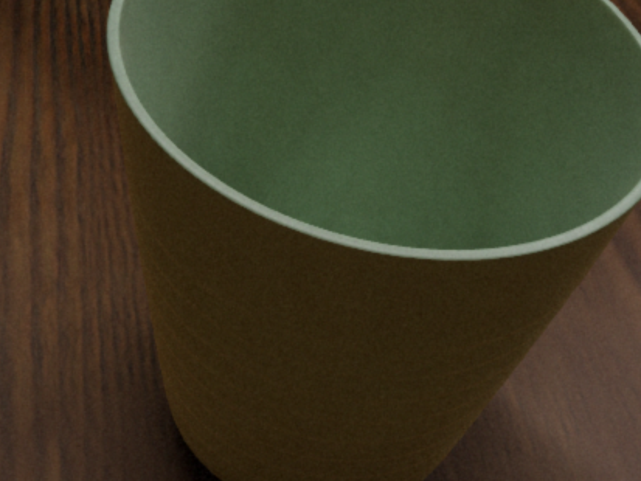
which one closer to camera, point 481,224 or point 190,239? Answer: point 190,239
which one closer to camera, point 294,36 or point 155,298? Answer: point 155,298
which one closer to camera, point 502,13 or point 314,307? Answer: point 314,307
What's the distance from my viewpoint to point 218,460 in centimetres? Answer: 17 cm
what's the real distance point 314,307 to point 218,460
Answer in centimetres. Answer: 6 cm
